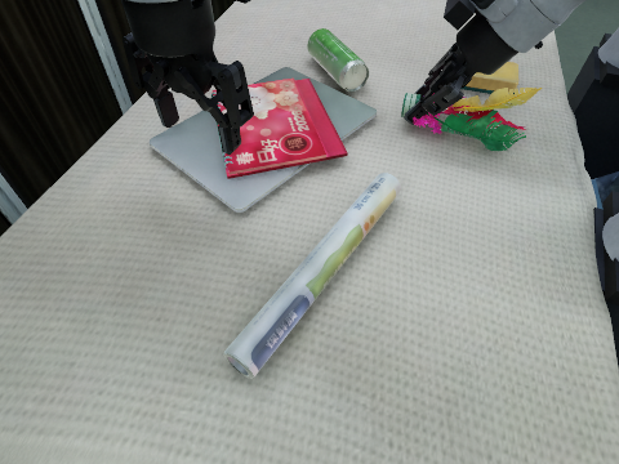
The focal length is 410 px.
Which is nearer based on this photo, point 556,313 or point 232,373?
point 232,373

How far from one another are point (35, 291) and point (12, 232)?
11.0cm

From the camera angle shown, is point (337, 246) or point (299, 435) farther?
point (337, 246)

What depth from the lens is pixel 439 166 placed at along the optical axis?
1.982 ft

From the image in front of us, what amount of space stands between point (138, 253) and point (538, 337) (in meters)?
0.47

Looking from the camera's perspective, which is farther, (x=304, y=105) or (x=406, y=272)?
(x=304, y=105)

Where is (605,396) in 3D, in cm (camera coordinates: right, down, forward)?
(28.6, 15.9, 39.6)

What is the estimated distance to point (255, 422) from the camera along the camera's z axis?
1.236ft

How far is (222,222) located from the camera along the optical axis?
0.53 m

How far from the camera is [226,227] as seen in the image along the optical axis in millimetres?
525

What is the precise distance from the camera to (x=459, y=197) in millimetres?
564

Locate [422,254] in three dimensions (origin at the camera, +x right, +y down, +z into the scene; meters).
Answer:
(0.139, 0.028, 0.501)

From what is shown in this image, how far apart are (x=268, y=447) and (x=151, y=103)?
0.59 m

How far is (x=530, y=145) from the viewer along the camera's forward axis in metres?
0.64

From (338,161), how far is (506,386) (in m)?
0.36

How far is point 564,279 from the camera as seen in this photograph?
18.95 inches

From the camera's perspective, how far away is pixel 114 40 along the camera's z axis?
49.40 inches
